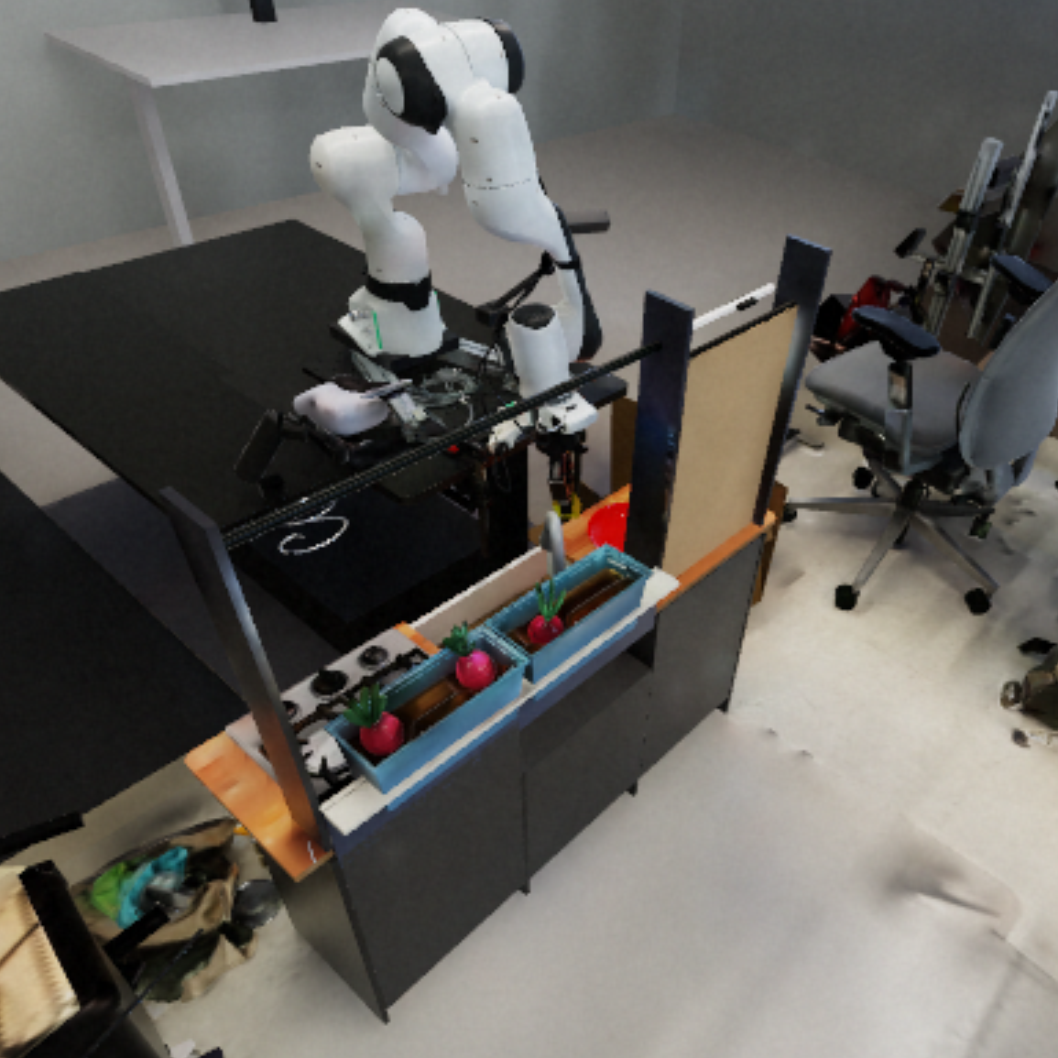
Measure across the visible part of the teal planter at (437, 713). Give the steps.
True span ≈ 11.4 cm
Edge pixels: (409, 670), (456, 741)
Span in the image = sqrt((456 - 409)^2 + (741 - 670)^2) = 85 px
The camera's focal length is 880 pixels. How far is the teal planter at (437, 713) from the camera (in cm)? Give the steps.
Distance from the camera = focal length * true span / span in the image = 880 * 11.4 / 85 = 118.0 cm
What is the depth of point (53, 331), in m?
1.82
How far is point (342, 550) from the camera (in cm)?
223.2
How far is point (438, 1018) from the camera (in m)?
1.57
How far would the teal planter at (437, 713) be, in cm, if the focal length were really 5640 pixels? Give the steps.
Distance from the camera = focal length * true span / span in the image = 5640 * 11.4 / 85 = 756.4 cm
